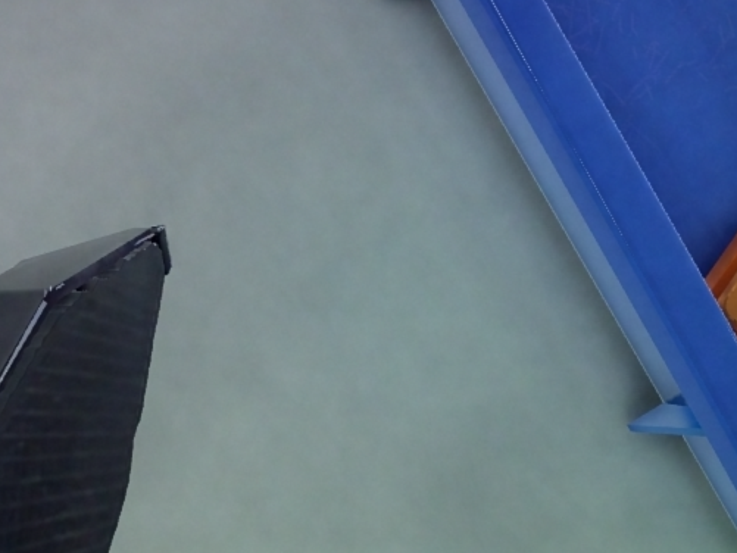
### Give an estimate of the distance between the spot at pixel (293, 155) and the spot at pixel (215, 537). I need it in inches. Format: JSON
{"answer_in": 3.6}

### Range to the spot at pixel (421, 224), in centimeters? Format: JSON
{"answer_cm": 23.3}

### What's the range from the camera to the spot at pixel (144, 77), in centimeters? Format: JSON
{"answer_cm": 23.1}

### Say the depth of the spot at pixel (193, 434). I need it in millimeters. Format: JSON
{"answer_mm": 221}

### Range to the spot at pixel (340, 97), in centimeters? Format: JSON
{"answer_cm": 23.5}

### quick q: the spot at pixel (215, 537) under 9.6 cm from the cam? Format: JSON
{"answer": false}

